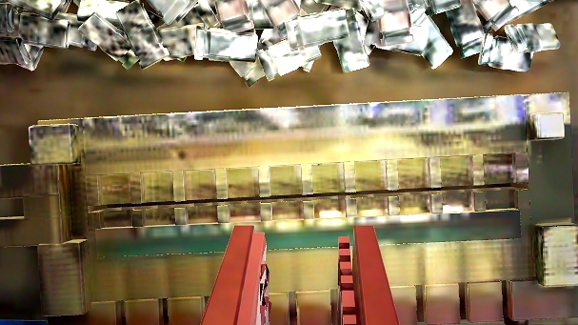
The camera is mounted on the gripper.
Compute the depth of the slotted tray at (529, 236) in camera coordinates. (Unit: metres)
0.156m.
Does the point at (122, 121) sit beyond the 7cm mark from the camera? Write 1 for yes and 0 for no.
1
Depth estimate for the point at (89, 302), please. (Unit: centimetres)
16.1cm.
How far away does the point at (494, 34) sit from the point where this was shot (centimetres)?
17.2cm.
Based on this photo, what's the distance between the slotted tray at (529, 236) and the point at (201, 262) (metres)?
0.091m.
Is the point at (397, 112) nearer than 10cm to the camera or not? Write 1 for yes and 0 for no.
0
